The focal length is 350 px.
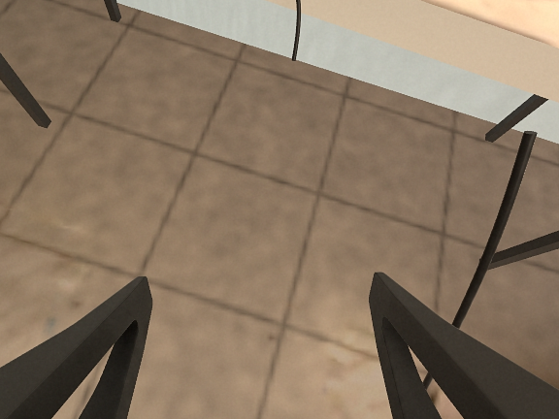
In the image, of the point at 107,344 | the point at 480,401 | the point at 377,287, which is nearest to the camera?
the point at 480,401

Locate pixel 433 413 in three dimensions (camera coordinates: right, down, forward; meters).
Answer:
(0.043, 0.057, 0.100)

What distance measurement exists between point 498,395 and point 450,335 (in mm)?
19

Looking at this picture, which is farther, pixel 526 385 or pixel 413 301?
pixel 413 301

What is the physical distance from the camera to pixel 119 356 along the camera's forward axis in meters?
0.108

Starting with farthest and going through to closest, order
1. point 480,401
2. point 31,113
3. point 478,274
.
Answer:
point 31,113 → point 478,274 → point 480,401

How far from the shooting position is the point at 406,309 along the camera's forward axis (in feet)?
0.312

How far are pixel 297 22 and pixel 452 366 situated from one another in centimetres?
19.2

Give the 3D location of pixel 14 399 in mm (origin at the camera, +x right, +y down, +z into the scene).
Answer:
(-49, 35, 63)

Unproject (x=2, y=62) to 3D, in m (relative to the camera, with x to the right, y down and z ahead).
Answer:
(-0.664, -0.352, 0.817)

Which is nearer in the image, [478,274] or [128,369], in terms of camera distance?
[128,369]

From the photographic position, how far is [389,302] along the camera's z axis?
106 mm

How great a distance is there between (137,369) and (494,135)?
1410 millimetres

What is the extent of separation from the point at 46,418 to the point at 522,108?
1.372m

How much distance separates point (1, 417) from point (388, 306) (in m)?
0.094

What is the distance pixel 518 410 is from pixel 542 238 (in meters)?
1.018

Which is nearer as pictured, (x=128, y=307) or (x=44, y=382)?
(x=44, y=382)

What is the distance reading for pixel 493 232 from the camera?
0.941 ft

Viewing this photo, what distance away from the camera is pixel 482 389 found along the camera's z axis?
0.214ft

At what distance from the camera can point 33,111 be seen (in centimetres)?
96.4

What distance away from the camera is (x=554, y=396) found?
6.4cm

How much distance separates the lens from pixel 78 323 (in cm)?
8.9

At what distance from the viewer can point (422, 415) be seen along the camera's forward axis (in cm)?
9.9
